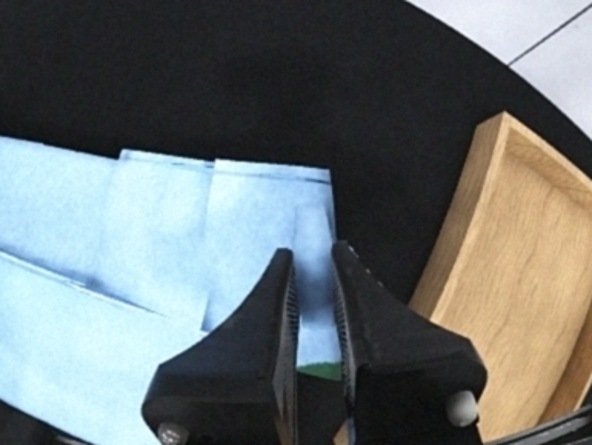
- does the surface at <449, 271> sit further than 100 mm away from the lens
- Yes.
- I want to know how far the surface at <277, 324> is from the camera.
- 72 mm.
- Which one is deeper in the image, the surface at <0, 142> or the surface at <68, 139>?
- The surface at <68, 139>.
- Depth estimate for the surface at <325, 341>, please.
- 127 mm.
